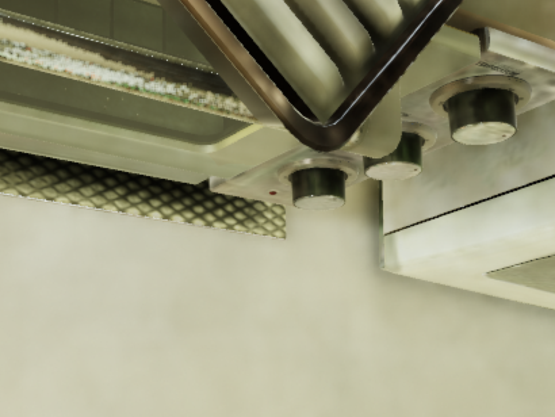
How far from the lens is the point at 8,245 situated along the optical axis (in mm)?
531

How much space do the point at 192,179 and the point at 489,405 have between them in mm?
291

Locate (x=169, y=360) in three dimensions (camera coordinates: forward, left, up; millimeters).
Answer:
(572, 63, -89)

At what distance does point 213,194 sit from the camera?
0.619m

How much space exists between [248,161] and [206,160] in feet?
0.074

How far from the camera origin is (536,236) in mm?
562

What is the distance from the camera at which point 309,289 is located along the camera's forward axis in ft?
2.122

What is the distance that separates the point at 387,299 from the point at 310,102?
1.307 feet

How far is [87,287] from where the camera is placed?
553 mm

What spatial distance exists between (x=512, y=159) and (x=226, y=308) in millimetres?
192

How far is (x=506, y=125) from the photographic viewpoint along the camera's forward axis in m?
0.438

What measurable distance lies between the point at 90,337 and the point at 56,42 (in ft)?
0.908

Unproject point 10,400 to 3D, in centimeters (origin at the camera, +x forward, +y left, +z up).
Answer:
(51.0, 14.1, -10.1)

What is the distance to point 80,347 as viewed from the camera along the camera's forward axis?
1.776ft

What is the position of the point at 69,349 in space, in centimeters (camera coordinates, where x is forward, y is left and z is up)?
(53.7, 11.5, -7.8)

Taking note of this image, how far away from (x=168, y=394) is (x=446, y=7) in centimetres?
30.5

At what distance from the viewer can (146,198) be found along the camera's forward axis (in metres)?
0.589

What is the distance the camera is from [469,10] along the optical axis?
15.91 inches
